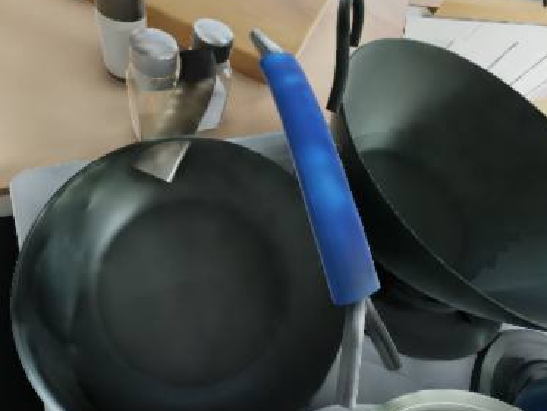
Compare the depth of the black wok located at <487, 184> and the small frying pan located at <178, 245>; which is closer to the camera? Format: JSON
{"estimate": "small frying pan"}

does the spot at <338, 30> sit further than 0.4 meters away from the lens
Format: JSON
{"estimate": false}

Quick one: depth of the spot at <304, 137> in m? Format: JSON
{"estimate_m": 0.125}

Pick the nearer of the spot at <229, 116> and the spot at <216, 326>. Format: JSON
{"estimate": "spot at <216, 326>"}

